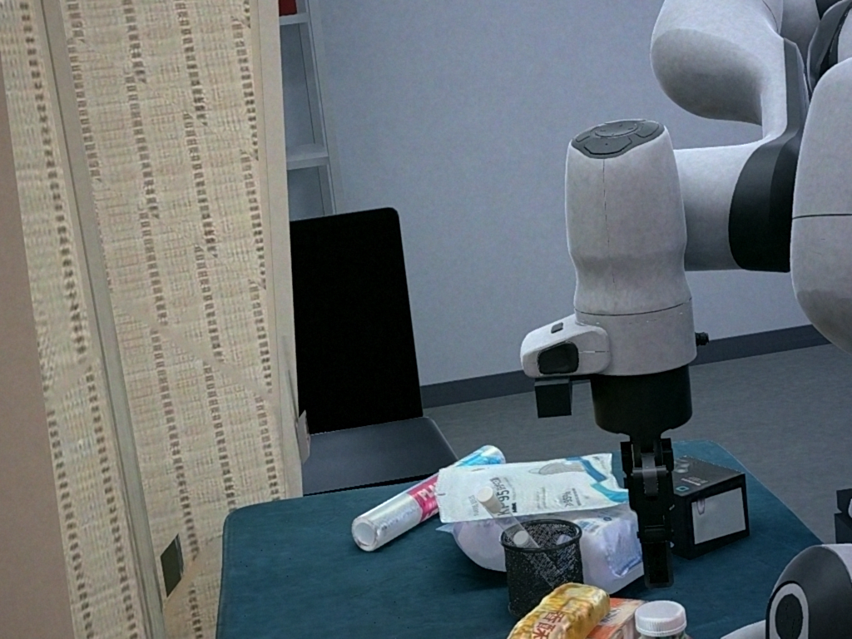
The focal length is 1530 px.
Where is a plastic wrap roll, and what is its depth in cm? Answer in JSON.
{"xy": [364, 526], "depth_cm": 193.0}
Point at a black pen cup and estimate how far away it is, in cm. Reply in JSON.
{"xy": [521, 599], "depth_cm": 164.7}
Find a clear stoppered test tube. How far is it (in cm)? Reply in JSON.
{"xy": [502, 511], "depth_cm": 158.9}
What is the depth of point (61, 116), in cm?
144.7
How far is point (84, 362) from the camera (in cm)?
147.9
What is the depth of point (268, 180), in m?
2.158
